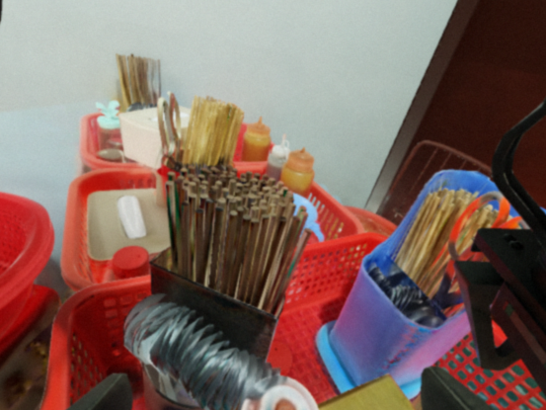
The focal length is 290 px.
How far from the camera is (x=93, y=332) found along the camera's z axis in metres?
0.303

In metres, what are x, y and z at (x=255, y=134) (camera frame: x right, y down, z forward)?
(-0.043, -0.166, 0.682)

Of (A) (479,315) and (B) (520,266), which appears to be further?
(A) (479,315)

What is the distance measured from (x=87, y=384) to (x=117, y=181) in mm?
363

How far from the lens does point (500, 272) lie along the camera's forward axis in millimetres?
141

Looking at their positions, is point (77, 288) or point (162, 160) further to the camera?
point (162, 160)

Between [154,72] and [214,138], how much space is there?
344 mm

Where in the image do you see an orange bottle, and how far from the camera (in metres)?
(259, 153), 0.702 metres

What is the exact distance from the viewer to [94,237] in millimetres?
387

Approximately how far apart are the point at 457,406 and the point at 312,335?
386 mm

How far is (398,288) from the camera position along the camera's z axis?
0.330 m

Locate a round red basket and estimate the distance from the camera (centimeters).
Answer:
(38, 234), 52.9 centimeters

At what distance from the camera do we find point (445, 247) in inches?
13.11

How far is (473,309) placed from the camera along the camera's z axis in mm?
170

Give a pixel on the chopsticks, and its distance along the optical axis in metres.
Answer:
[223,137], 0.508 metres

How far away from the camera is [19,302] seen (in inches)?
19.90

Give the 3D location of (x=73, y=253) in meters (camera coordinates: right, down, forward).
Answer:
(-0.243, 0.059, 0.346)

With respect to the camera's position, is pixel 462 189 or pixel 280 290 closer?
pixel 280 290

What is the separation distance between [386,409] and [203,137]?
1.455 feet

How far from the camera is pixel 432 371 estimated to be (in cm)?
8.6
